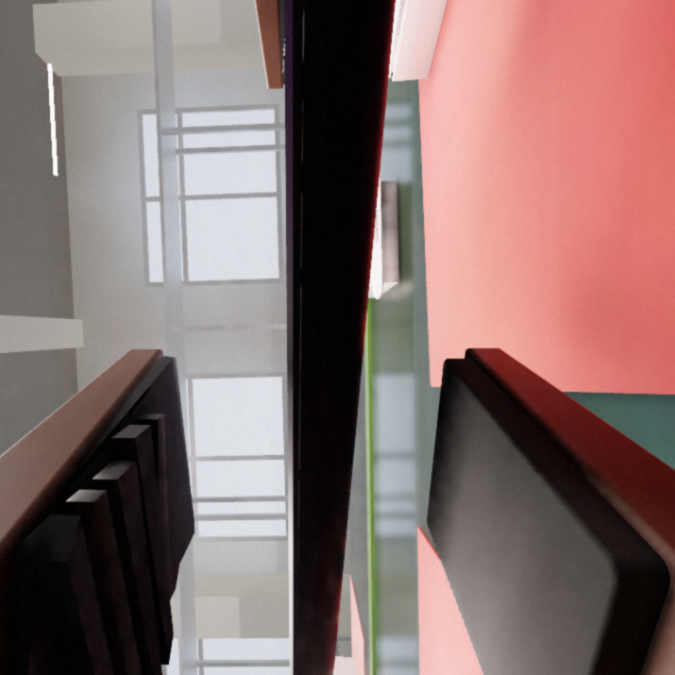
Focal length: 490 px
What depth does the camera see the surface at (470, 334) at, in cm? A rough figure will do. It's roughly 36 centimetres from the lens.
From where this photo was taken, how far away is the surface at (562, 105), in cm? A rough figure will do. The depth is 24 centimetres.
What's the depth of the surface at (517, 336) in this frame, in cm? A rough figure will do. 28 centimetres from the camera.
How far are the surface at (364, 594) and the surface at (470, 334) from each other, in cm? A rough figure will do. Somewhere around 90 centimetres.
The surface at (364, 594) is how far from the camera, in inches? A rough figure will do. The surface at (364, 594) sits about 42 inches away.
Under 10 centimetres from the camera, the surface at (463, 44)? no
